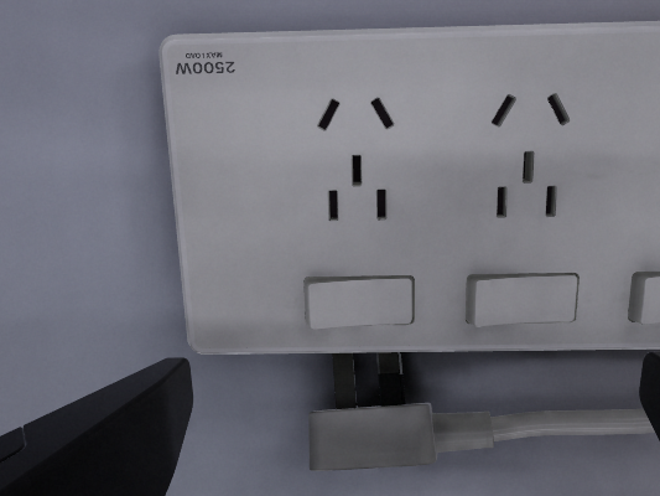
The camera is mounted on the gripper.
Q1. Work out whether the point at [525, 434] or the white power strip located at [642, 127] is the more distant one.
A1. The point at [525, 434].

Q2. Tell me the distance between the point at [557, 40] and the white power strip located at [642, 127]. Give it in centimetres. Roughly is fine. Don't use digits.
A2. Three centimetres.

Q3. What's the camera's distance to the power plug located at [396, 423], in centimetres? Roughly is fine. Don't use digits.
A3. Sixteen centimetres.

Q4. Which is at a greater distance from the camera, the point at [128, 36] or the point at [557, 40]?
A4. The point at [128, 36].

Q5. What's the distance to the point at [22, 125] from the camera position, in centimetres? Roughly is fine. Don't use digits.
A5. Eighteen centimetres.

